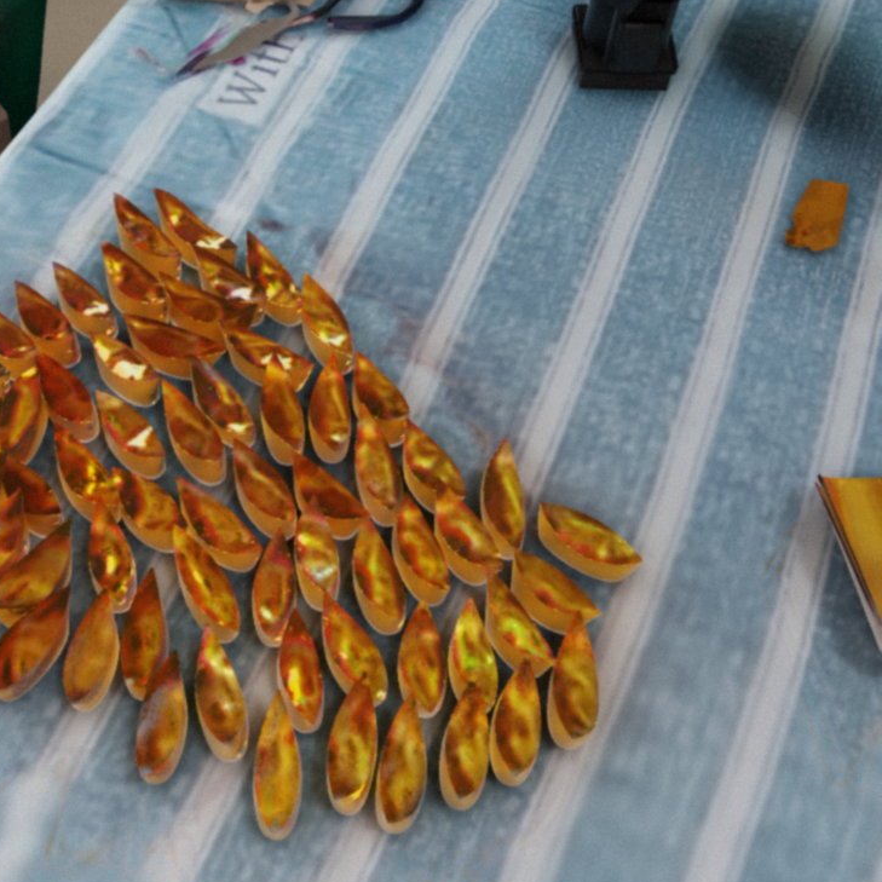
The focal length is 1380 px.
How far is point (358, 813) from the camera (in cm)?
64.7
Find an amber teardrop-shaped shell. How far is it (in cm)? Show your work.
Pixel: (356, 737)
Endpoints: (346, 815), (358, 678)
Span in pixels = √((358 − 346)² + (815 − 678)²) = 138 px
Real span ≈ 6.1 cm
Depth = focal length × real span / span in pixels = 1380 × 6.1 / 138 = 61.0 cm
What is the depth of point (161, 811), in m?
0.648
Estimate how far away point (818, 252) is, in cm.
84.8
